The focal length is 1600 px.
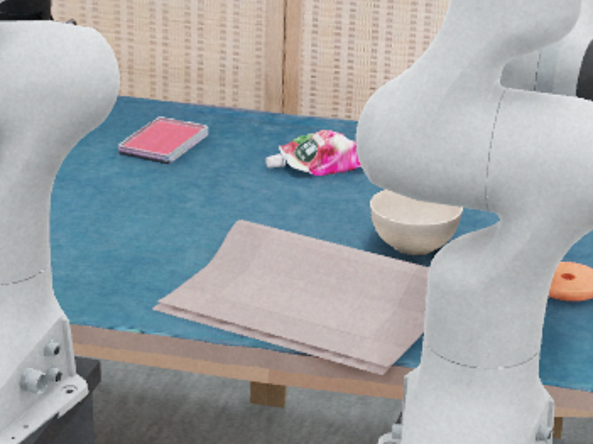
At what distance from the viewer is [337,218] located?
6.886 feet

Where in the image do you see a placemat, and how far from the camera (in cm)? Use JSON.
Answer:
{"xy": [301, 306], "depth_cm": 186.9}

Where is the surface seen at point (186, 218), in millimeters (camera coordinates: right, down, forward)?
(-143, -4, 2088)

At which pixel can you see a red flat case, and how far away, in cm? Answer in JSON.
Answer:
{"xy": [147, 142], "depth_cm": 227.9}

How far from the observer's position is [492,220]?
82.92 inches

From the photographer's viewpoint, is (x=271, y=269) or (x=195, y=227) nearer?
(x=271, y=269)

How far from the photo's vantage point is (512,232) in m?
1.388

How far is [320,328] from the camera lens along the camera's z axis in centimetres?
182.2

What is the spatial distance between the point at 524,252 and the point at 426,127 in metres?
0.140

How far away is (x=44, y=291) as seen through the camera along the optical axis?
161.2 cm

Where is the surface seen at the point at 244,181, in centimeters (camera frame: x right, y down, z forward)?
(-7.2, -5.6, 219.9)

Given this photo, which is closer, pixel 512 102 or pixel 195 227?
pixel 512 102

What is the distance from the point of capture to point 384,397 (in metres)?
3.023

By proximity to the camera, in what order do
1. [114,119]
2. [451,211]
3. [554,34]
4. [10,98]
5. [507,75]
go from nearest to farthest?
1. [554,34]
2. [10,98]
3. [507,75]
4. [451,211]
5. [114,119]

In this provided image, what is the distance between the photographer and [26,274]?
5.189 feet

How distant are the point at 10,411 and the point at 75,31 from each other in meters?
0.378

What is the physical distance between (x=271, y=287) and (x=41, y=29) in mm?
519

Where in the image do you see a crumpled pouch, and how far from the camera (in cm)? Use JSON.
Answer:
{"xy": [306, 154], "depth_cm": 223.6}

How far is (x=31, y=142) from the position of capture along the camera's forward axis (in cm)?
151.3

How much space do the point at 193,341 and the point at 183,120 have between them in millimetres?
655
